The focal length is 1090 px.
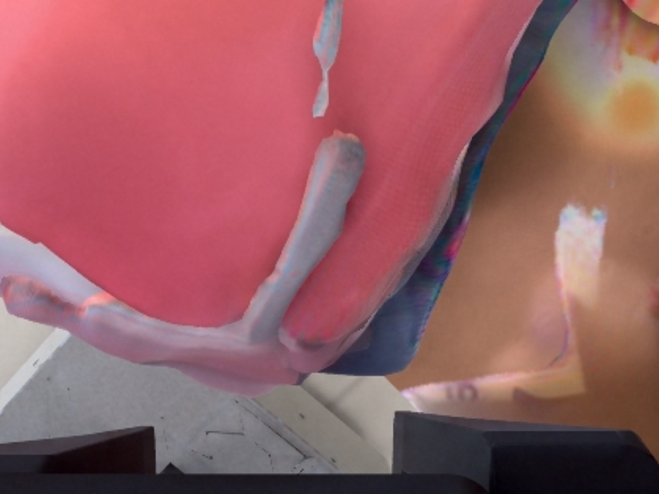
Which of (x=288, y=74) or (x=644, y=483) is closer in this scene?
(x=644, y=483)

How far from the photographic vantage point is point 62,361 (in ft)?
4.025

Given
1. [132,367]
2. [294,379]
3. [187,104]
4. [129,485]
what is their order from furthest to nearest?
[132,367], [294,379], [187,104], [129,485]

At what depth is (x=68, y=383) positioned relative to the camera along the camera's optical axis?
4.045 feet

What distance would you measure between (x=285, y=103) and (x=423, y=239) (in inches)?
2.32

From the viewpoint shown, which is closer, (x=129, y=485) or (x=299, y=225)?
(x=129, y=485)

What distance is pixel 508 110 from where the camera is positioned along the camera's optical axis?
0.376 meters

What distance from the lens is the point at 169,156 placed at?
11.11 inches

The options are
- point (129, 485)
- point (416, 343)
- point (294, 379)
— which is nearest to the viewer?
point (129, 485)

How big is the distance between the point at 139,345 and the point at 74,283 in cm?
2.5

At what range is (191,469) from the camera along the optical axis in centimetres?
127.3

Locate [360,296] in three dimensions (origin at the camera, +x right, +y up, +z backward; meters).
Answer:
(0.009, -0.014, -0.307)

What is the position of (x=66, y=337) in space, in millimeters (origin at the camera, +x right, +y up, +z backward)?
(-298, -102, -1221)

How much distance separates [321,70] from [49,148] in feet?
0.241

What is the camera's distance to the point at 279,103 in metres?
0.280

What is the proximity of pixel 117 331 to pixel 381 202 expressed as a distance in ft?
0.267

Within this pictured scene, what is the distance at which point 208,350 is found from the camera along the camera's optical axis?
0.305 metres

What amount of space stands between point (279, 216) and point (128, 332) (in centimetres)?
5.5

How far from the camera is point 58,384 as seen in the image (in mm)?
1233

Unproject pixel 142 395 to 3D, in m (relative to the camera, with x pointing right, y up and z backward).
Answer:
(-0.215, -0.171, -1.243)

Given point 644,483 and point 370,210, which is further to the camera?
point 370,210

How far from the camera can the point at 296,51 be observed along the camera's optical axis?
0.279 metres
